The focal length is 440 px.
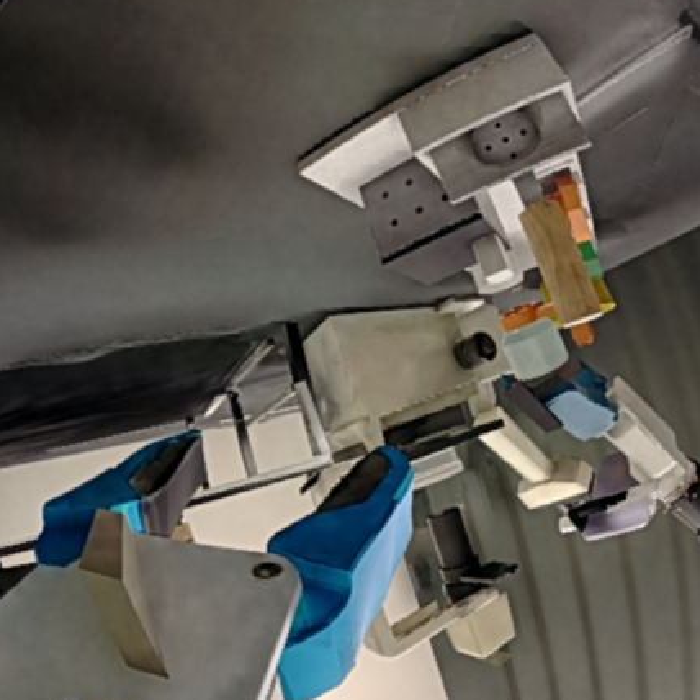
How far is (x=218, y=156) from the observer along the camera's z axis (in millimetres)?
192

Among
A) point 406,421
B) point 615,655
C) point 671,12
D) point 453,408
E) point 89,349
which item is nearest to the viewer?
point 671,12

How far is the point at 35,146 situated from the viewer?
5.44 inches

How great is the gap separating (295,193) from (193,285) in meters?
0.122

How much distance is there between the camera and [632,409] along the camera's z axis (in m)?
0.334

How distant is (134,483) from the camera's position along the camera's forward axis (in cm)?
13.3

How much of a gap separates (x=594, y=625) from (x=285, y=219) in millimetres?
1442

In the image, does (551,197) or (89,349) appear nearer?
(551,197)

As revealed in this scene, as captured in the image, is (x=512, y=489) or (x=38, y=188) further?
(x=512, y=489)

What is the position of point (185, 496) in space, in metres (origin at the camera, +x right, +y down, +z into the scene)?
(-0.068, 0.058, 0.164)

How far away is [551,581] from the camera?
114.8 centimetres

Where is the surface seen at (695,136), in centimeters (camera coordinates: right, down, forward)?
(25.1, -17.1, 22.9)

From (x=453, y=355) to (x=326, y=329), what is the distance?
16.4 centimetres

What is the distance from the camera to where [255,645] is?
0.065 metres

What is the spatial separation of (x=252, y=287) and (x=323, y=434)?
0.545 feet

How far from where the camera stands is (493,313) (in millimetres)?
570

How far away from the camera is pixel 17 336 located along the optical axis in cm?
28.1
